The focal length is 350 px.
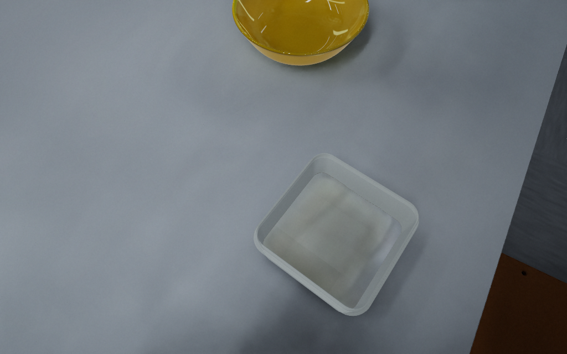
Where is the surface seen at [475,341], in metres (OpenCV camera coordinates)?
(0.378, 0.325, 0.690)

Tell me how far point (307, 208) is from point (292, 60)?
16.5 centimetres

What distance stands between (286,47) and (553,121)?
1321 millimetres

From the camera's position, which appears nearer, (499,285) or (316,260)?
(316,260)

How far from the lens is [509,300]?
2.371 feet

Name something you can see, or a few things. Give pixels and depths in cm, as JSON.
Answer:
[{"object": "plastic container", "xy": [326, 162], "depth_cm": 29.8}]

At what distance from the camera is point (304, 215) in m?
0.294

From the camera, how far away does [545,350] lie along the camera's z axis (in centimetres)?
68.1

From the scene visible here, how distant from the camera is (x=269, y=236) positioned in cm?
28.6

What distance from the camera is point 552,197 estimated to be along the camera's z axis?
115.4 cm

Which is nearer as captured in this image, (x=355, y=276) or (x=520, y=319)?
(x=355, y=276)

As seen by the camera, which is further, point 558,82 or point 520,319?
point 558,82

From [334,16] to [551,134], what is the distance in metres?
1.234

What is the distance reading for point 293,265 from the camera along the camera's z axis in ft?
0.910

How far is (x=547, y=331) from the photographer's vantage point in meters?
0.696

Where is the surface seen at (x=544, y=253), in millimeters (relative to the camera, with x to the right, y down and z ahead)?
(798, 233, 1072)

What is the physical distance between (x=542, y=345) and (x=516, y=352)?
0.184ft

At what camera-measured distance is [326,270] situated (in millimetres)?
276
